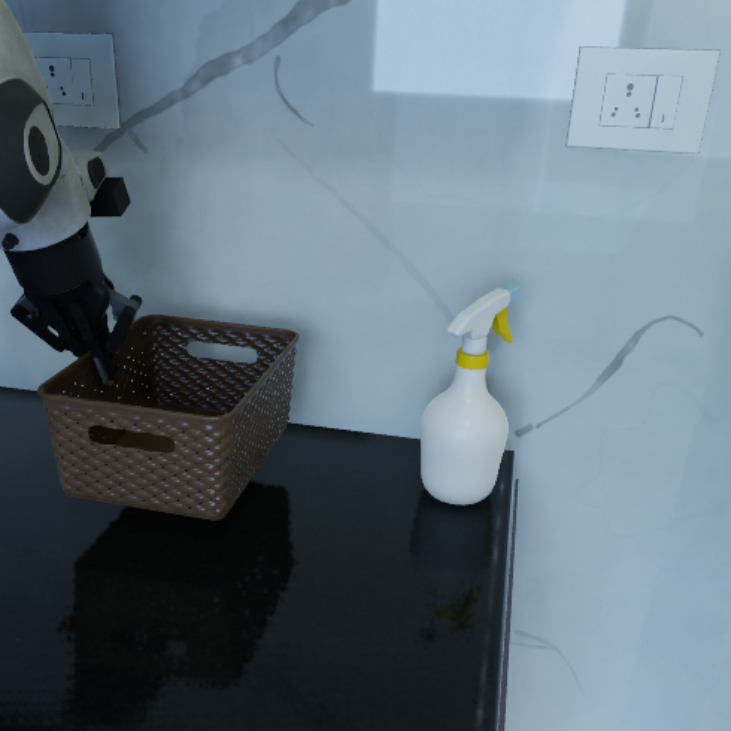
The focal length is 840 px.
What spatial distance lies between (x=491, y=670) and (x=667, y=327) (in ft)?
1.448

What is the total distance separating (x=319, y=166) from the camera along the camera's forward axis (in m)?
0.911

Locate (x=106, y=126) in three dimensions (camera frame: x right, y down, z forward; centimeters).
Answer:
(-28.0, -25.3, 93.2)

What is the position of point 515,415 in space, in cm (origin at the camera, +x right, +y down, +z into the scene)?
(16.8, 6.0, 96.4)

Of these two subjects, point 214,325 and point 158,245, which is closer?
point 214,325

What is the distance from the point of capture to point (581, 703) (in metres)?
1.082

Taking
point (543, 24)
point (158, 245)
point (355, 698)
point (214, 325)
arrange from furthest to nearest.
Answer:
point (158, 245) → point (214, 325) → point (543, 24) → point (355, 698)

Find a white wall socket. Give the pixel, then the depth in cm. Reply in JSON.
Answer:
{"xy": [689, 130], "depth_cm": 83.3}

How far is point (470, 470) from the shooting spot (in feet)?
2.720

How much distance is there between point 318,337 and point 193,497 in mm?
308

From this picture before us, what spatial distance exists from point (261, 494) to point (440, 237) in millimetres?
327

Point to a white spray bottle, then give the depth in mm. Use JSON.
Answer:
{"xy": [460, 446], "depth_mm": 817}

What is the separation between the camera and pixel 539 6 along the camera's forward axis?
82.6 cm

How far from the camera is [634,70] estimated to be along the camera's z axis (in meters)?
0.825

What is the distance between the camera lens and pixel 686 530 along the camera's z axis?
0.973 meters

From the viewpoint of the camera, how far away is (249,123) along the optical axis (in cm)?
90.9

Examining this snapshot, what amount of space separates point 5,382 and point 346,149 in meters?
0.538

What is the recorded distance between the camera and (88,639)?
0.627m

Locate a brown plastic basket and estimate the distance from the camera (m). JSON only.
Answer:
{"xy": [179, 458], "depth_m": 0.706}

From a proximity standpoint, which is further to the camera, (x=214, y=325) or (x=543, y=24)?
(x=214, y=325)
